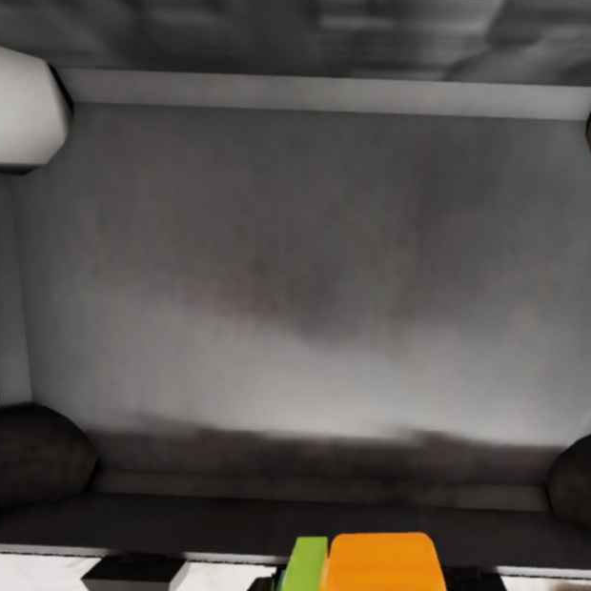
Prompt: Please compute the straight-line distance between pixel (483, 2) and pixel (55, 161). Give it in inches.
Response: 7.9

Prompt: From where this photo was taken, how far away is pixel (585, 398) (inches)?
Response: 5.8

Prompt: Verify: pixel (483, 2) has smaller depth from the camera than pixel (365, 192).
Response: yes

